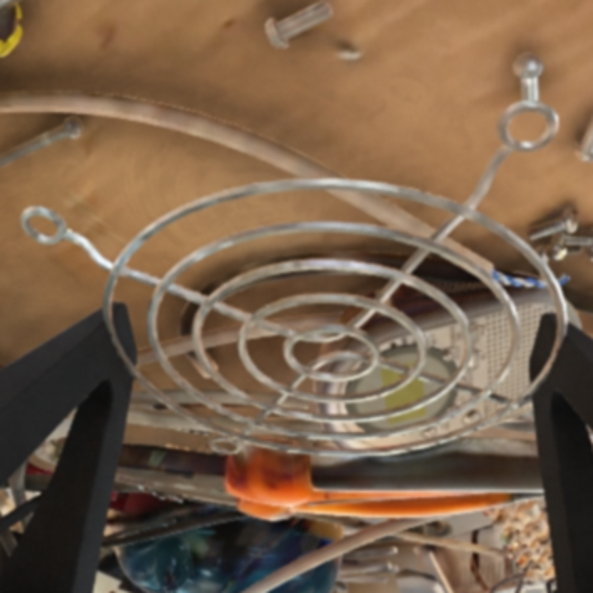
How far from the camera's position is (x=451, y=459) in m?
0.219

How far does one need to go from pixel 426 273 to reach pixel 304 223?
0.376ft

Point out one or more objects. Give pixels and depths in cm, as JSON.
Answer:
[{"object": "wire fan guard", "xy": [520, 146], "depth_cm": 7.8}]

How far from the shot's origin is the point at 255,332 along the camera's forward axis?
21.4 cm

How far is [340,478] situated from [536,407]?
11.8 cm

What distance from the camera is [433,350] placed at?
19.3 cm

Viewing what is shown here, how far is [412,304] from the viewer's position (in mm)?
189

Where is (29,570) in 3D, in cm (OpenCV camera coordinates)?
(-4.4, 4.7, 9.7)

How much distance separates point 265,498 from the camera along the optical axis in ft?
0.741

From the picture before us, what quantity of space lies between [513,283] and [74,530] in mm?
139

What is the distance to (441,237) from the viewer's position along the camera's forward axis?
8.8 centimetres

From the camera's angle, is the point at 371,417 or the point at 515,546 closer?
the point at 371,417

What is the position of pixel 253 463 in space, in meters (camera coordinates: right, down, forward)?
(-0.015, 0.058, 0.220)

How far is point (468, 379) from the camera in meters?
0.199

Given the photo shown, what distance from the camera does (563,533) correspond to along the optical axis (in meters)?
0.098

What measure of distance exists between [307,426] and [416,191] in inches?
6.16

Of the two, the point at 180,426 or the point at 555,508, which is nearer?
the point at 555,508

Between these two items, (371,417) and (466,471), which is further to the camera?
(466,471)
